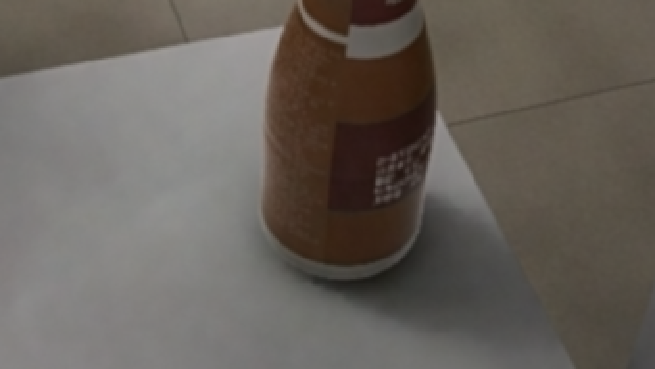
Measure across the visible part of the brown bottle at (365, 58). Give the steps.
Real size ≈ 5.2 cm
Endpoints: (275, 55), (433, 61)
Size in pixels = √((433 − 275)² + (61 − 55)²) = 158 px
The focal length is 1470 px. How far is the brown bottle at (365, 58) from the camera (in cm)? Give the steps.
Depth = focal length × real size ÷ size in pixels = 1470 × 5.2 ÷ 158 = 48.4 cm
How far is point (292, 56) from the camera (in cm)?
47.3
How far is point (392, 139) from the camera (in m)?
0.478
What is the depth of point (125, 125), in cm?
57.9
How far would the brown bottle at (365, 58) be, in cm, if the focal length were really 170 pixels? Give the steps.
Depth = focal length × real size ÷ size in pixels = 170 × 5.2 ÷ 158 = 5.6 cm
